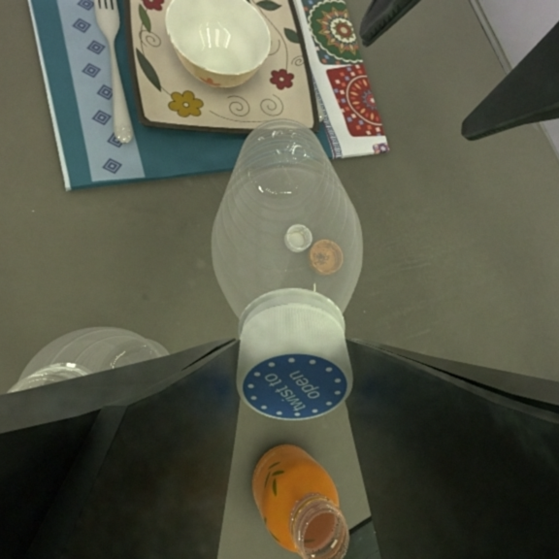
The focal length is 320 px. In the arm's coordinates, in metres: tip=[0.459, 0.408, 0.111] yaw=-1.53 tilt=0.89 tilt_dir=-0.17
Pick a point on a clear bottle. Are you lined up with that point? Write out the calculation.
Clear bottle: at (304, 227)
Spot straight below the gripper: (265, 337)
Error right in the picture ≈ 0.007 m
Error up in the picture ≈ 0.034 m
Picture right, in the arm's axes = (cos(yaw), sin(yaw)) = (cos(-1.53), sin(-1.53)) = (0.041, -0.999)
Picture up, in the arm's axes = (-sin(yaw), cos(yaw)) = (0.999, 0.041)
Move = error right × picture right + error up × picture up = 0.007 × (0.041, -0.999) + 0.034 × (0.999, 0.041) = (0.034, -0.006) m
Goal = tip + move = (0.459, 0.408) + (0.034, -0.006) = (0.493, 0.402) m
Length of the move = √(0.034² + (-0.006)²) = 0.035 m
Lined up (within 0.02 m)? 0.035 ≥ 0.02, so no
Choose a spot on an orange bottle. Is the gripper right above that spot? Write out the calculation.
Orange bottle: at (310, 512)
Spot straight below the gripper: (265, 337)
Error right in the picture ≈ 0.057 m
Error up in the picture ≈ -0.114 m
Picture right, in the arm's axes = (cos(yaw), sin(yaw)) = (cos(-1.53), sin(-1.53)) = (0.041, -0.999)
Picture up, in the arm's axes = (-sin(yaw), cos(yaw)) = (0.999, 0.041)
Move = error right × picture right + error up × picture up = 0.057 × (0.041, -0.999) + (-0.114) × (0.999, 0.041) = (-0.112, -0.062) m
Goal = tip + move = (0.459, 0.408) + (-0.112, -0.062) = (0.347, 0.346) m
Length of the move = √((-0.112)² + (-0.062)²) = 0.128 m
Lined up (within 0.02 m)? 0.128 ≥ 0.02, so no
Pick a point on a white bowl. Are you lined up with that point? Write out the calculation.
White bowl: at (208, 40)
Spot straight below the gripper: (265, 337)
Error right in the picture ≈ -0.028 m
Error up in the picture ≈ 0.354 m
Picture right, in the arm's axes = (cos(yaw), sin(yaw)) = (cos(-1.53), sin(-1.53)) = (0.041, -0.999)
Picture up, in the arm's axes = (-sin(yaw), cos(yaw)) = (0.999, 0.041)
Move = error right × picture right + error up × picture up = -0.028 × (0.041, -0.999) + 0.354 × (0.999, 0.041) = (0.352, 0.042) m
Goal = tip + move = (0.459, 0.408) + (0.352, 0.042) = (0.811, 0.450) m
Length of the move = √(0.352² + 0.042²) = 0.354 m
Lined up (within 0.02 m)? 0.354 ≥ 0.02, so no
